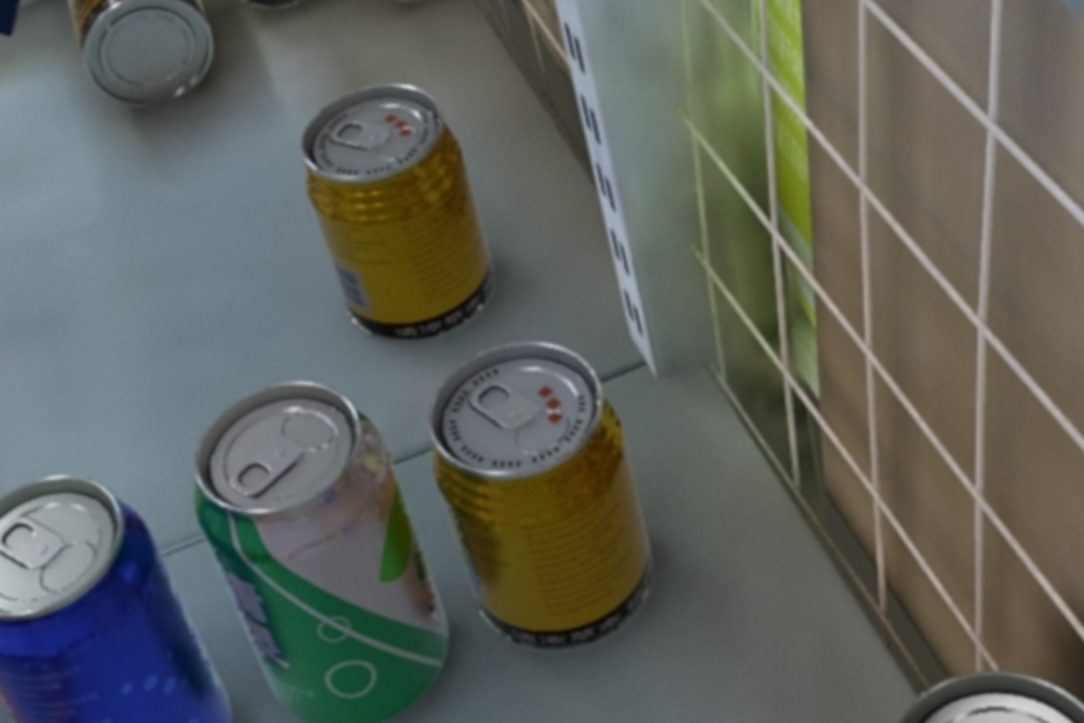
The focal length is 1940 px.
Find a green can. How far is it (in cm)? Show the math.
Position in the image: (326, 540)
Edge pixels: (227, 588), (413, 523)
Size in pixels = √((413 − 227)² + (588 − 523)²) = 197 px
Real size ≈ 6.4 cm
Depth = focal length × real size / size in pixels = 1940 × 6.4 / 197 = 63.0 cm
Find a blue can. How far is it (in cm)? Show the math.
Position in the image: (96, 631)
Edge pixels: (0, 696), (185, 604)
Size in pixels = √((185 − 0)² + (696 − 604)²) = 207 px
Real size ≈ 6.4 cm
Depth = focal length × real size / size in pixels = 1940 × 6.4 / 207 = 60.0 cm
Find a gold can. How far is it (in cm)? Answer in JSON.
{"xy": [166, 28], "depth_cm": 97.1}
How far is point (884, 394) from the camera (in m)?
0.62
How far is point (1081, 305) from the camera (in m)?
0.47
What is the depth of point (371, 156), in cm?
77.7
